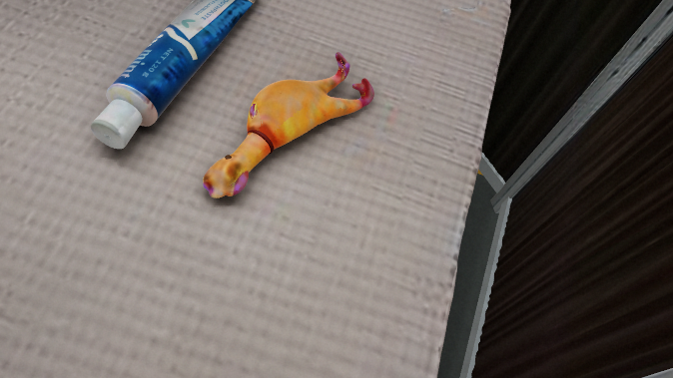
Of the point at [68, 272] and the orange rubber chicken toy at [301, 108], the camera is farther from the orange rubber chicken toy at [301, 108].
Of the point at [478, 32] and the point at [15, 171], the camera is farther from the point at [478, 32].
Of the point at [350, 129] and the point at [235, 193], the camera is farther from the point at [350, 129].
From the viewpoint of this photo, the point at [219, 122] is 0.39 m away.
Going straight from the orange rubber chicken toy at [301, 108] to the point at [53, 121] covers 0.17 m.
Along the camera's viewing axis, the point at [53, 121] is 0.37 m out.
